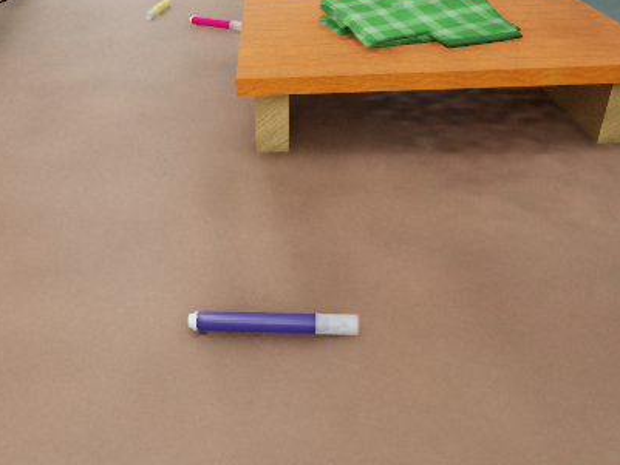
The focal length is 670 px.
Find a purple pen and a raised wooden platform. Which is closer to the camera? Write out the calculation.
Purple pen: pixel (220, 317), depth ~ 52.9 cm
Raised wooden platform: pixel (594, 91), depth ~ 79.1 cm
Depths: 52.9 < 79.1
Closer to the camera: purple pen
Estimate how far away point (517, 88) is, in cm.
95.9
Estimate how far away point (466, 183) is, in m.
0.728
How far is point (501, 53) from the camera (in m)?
0.774
